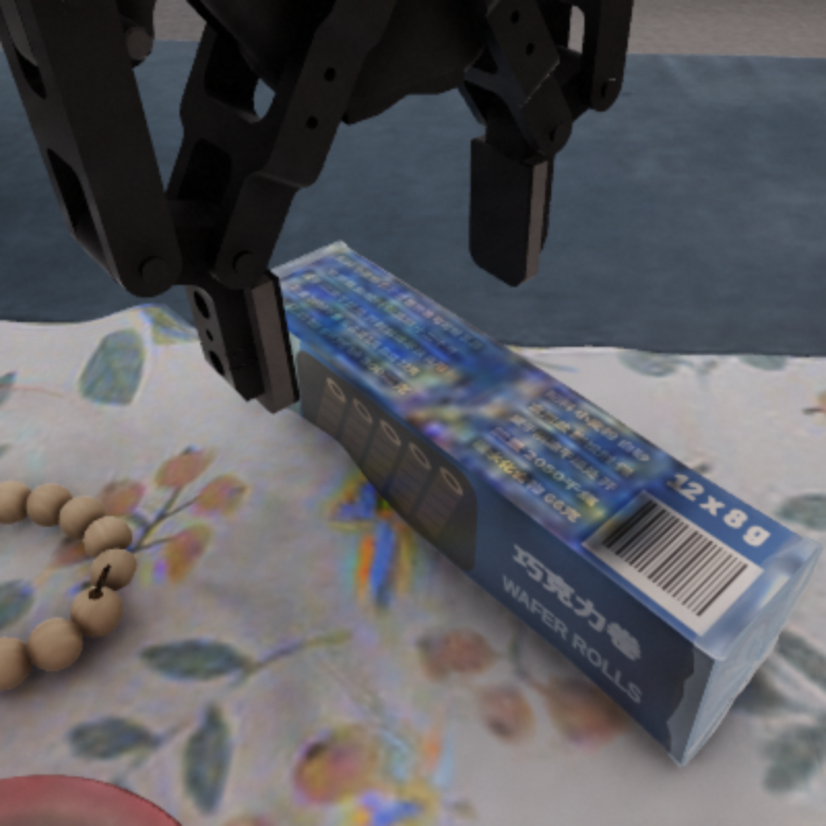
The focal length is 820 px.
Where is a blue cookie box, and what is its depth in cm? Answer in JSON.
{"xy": [649, 544], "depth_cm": 21.2}
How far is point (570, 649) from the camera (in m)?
0.238
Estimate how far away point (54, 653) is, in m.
0.234
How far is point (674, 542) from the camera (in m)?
0.212
